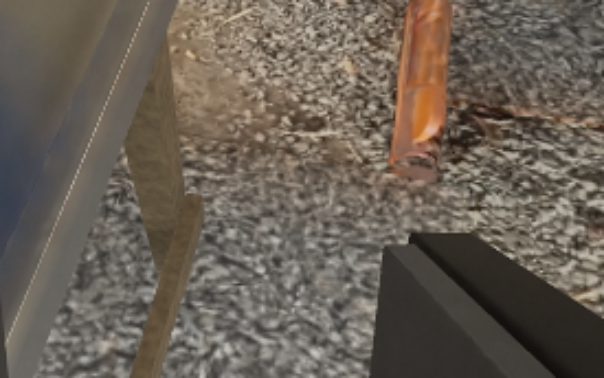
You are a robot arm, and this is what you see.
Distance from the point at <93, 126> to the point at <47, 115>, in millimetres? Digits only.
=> 39
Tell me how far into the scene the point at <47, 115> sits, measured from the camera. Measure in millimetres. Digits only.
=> 239
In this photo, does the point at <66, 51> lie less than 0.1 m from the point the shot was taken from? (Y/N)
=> N.
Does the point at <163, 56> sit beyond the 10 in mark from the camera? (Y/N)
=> Y.
